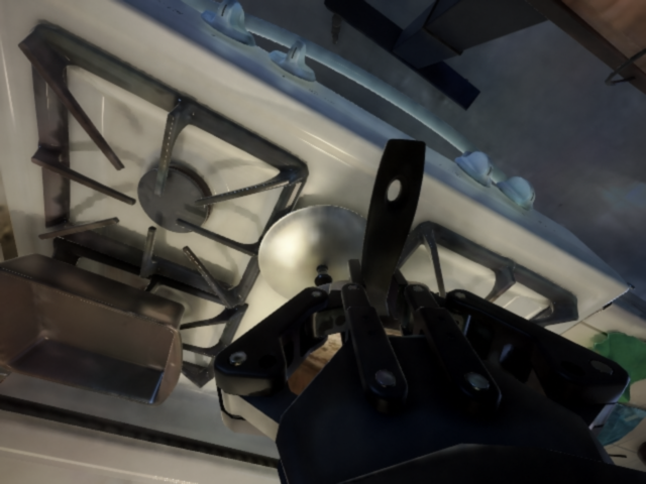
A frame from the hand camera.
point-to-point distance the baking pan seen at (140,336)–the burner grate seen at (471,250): 19 inches
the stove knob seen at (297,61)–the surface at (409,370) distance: 12 inches
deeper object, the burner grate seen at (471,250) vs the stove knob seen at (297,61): the burner grate
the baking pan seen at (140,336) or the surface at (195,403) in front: the baking pan seen at (140,336)
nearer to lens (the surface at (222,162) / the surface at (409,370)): the surface at (409,370)
